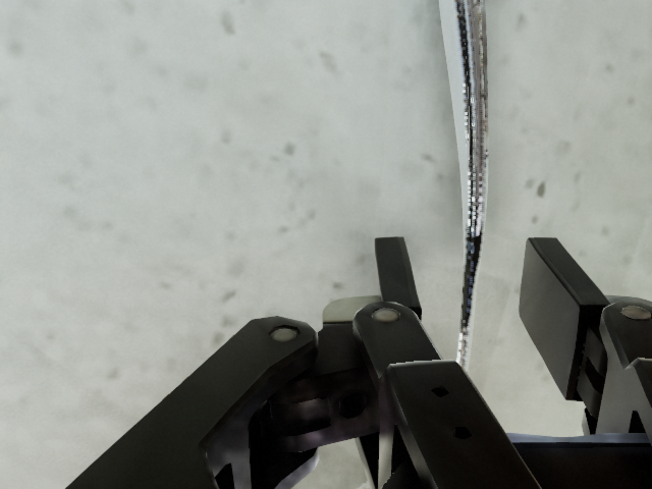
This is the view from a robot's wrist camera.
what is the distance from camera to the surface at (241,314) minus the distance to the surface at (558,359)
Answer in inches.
1.2
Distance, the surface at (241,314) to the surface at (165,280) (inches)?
0.8
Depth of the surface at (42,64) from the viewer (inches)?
5.5
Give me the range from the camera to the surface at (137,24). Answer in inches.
5.6
